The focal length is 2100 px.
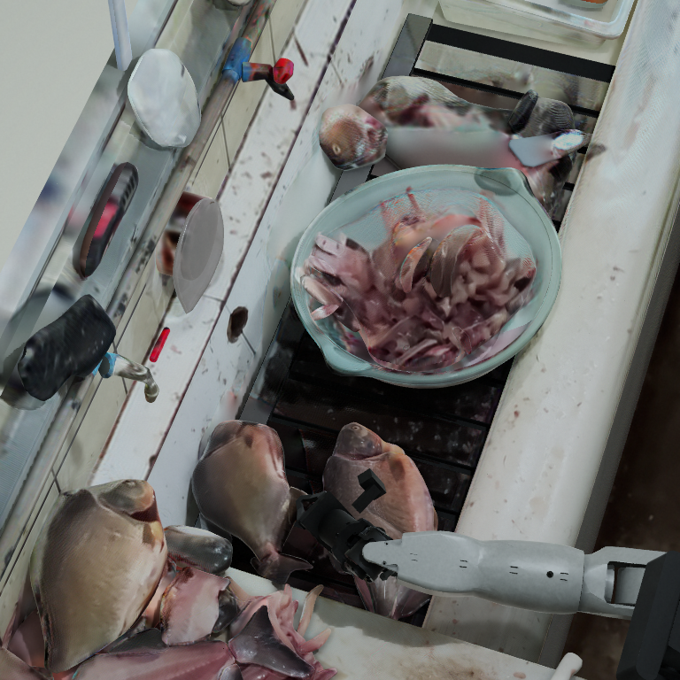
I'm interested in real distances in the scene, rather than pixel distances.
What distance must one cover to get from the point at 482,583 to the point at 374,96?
3.811 ft

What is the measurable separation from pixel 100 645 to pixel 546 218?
107.7 cm

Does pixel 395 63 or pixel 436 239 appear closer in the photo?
pixel 436 239

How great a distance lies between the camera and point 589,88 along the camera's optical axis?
158.00 inches

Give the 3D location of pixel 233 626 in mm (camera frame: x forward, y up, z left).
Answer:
(3254, -444, 165)

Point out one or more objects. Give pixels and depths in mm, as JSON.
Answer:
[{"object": "whole fish", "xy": [246, 508], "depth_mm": 3413}]

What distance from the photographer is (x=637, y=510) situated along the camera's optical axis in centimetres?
438.7

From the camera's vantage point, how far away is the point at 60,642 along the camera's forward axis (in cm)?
319.2

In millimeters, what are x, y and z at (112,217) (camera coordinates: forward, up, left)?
(3066, 179, 332)

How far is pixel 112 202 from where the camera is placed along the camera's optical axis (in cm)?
307.3

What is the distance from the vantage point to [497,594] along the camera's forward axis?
3.138m

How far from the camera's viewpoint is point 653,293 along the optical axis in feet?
13.106

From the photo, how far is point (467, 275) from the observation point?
11.704 feet

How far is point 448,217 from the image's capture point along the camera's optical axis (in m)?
3.660

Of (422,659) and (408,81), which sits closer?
(422,659)

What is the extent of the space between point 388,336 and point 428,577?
57.2cm

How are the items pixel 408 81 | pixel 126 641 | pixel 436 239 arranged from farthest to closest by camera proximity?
pixel 408 81
pixel 436 239
pixel 126 641

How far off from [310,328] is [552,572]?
0.664 m
